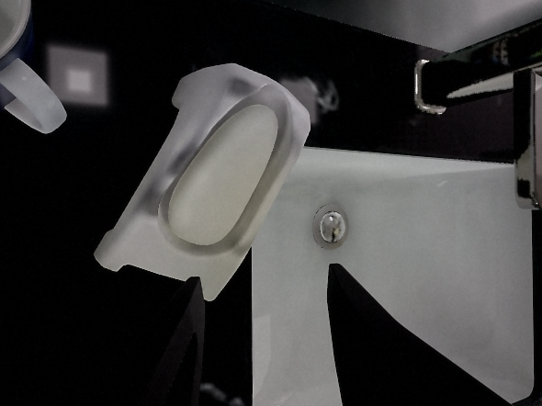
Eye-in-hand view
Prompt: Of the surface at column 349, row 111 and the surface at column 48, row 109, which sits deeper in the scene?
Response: The surface at column 349, row 111 is further.

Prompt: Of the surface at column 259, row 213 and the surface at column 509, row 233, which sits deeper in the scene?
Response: The surface at column 509, row 233 is further.

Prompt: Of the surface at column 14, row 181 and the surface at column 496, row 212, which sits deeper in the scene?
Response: The surface at column 496, row 212 is further.

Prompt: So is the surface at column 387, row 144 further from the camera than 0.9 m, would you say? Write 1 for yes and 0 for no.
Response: 0

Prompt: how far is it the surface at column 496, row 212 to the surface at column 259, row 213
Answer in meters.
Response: They're about 0.456 m apart.

